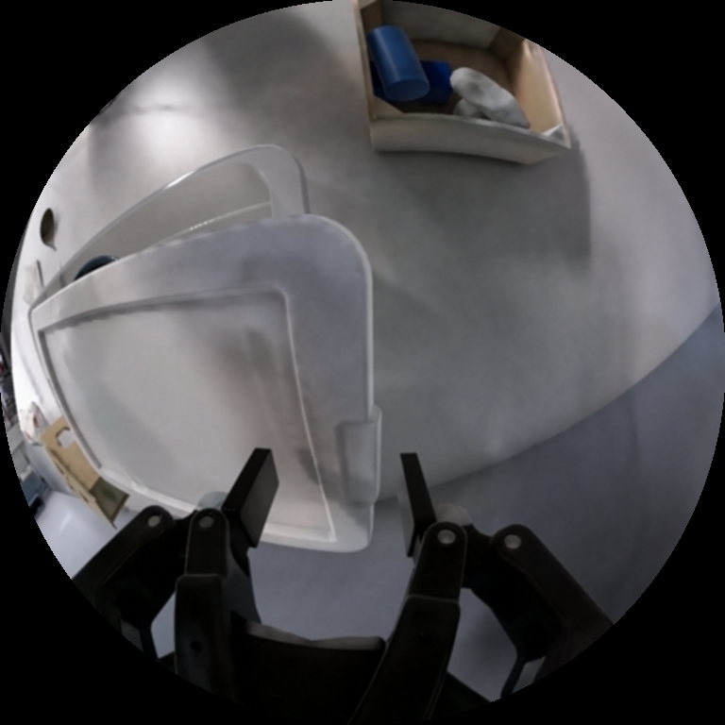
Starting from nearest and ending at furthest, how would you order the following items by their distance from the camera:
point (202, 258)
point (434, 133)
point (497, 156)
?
point (202, 258) → point (434, 133) → point (497, 156)

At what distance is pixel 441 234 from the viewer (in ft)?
0.56

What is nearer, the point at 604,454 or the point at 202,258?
the point at 202,258

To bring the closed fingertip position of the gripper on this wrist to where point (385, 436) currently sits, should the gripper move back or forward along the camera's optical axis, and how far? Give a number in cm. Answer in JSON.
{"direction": "forward", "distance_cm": 15.3}

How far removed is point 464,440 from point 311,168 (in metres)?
0.30

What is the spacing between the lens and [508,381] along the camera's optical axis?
0.22 m

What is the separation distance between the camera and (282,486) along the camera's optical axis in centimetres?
12.4

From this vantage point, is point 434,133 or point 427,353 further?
point 427,353

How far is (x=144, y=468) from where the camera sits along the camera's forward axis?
0.451 ft

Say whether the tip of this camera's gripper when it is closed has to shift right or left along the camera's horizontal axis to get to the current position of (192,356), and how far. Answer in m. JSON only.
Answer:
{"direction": "left", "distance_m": 0.061}

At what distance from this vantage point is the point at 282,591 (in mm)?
213

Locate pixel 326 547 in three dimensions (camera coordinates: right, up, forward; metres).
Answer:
(-0.026, -0.134, 0.146)

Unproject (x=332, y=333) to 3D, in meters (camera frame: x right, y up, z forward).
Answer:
(-0.009, 0.009, 0.075)

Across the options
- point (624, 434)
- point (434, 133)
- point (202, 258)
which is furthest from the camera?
point (624, 434)

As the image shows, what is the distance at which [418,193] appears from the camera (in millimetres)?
156

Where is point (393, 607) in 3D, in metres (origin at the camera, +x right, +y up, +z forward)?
(0.031, -0.250, 0.167)

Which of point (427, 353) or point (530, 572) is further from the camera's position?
point (427, 353)

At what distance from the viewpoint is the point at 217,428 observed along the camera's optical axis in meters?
0.11

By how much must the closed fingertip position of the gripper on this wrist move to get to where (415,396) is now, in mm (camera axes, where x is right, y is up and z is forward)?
(62, 12, 131)

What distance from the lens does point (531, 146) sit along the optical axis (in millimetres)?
95

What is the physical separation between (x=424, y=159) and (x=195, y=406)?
223mm

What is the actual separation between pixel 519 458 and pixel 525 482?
1.55 inches

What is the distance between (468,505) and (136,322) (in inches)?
13.44

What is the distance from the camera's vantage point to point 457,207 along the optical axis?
0.16 metres

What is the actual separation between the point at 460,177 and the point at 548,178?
0.308ft

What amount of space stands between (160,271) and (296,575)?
0.35m

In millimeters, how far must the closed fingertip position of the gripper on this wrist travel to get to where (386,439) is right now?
163
